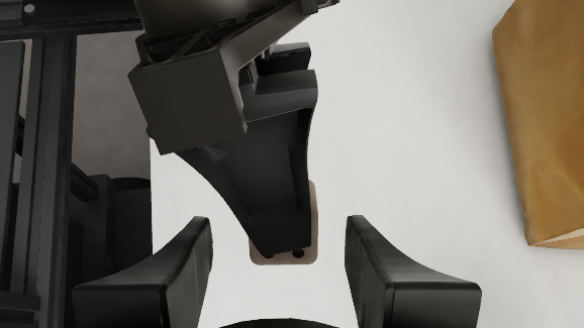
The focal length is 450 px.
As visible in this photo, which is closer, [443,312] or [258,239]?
[443,312]

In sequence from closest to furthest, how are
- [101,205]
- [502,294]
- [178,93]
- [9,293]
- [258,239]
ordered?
[178,93] → [258,239] → [9,293] → [502,294] → [101,205]

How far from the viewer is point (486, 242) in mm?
356

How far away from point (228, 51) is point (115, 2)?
35.5 centimetres

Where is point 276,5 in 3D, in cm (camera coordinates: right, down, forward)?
(-0.5, -4.9, 13.8)

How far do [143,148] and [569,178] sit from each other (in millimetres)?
1035

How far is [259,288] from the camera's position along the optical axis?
334 millimetres

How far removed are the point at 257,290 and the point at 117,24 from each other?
280 millimetres

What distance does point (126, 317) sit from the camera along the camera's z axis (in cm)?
11.7

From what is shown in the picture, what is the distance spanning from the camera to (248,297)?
331 millimetres

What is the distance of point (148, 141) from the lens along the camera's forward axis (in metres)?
1.175

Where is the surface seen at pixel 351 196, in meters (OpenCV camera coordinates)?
(0.047, 0.026, 0.363)

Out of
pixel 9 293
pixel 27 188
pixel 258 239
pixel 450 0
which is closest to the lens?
pixel 258 239

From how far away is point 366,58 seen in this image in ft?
1.350

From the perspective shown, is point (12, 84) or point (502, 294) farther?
point (12, 84)

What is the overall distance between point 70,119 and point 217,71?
0.384 m

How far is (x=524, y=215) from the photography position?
35.8 cm

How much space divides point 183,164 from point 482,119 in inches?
10.19

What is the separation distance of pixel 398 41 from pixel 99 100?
1.008 m

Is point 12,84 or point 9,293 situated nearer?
point 9,293

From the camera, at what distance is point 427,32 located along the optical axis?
1.395 ft

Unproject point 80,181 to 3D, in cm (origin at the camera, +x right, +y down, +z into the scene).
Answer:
(-36.8, 3.0, 77.5)

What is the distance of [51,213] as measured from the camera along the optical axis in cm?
36.6
